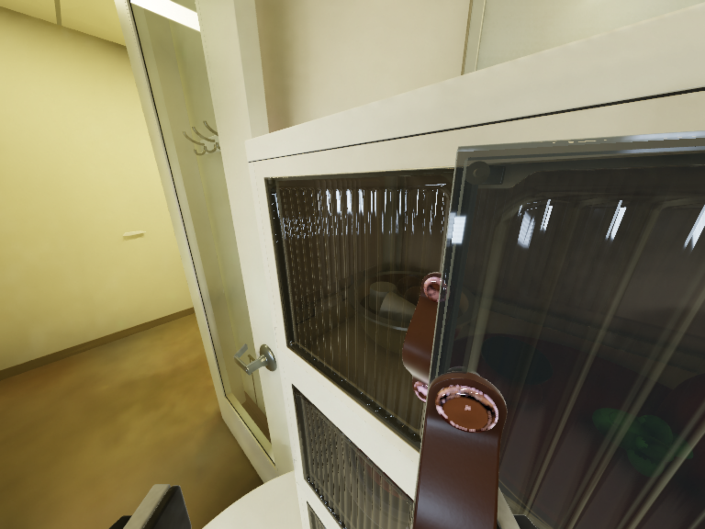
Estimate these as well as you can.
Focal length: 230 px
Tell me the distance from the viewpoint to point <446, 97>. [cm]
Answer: 10.4 centimetres
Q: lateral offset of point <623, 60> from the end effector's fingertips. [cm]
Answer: Right by 9.0 centimetres
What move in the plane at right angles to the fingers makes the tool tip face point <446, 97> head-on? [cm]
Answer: Right by 5.0 centimetres; up by 13.5 centimetres
